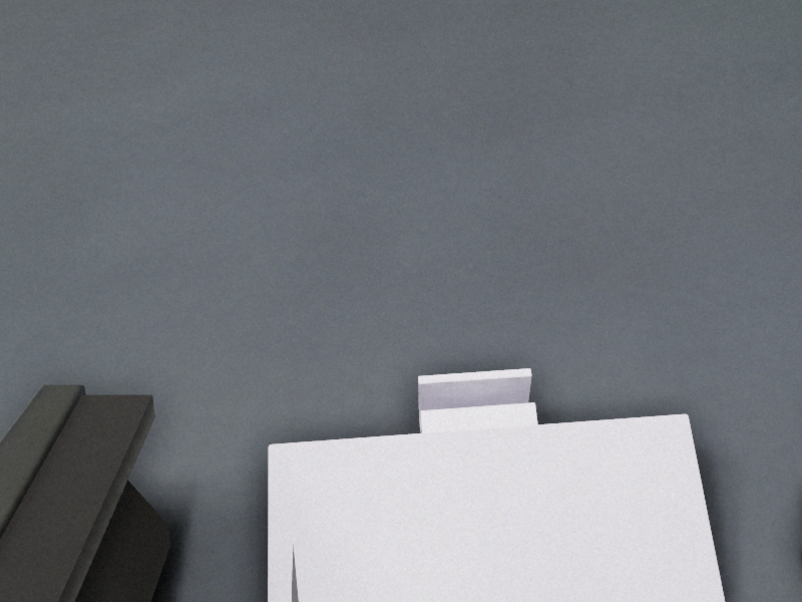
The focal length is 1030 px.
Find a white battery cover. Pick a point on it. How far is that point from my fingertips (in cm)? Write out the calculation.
Where the fingertips would meet: at (484, 421), depth ≈ 12.2 cm
White battery cover: at (366, 513), depth ≈ 11.6 cm
Ahead = object depth − fingertip depth = 11.6 − 12.2 = -0.6 cm
Right of the fingertips ≈ -1.4 cm
Down from the fingertips ≈ 0.9 cm
Total distance = √(ahead² + right² + down²) = √((-0.6)² + (-1.4)² + 0.9²) = 1.8 cm
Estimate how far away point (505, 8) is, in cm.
19.2
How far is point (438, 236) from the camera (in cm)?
15.2
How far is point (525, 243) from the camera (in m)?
0.151
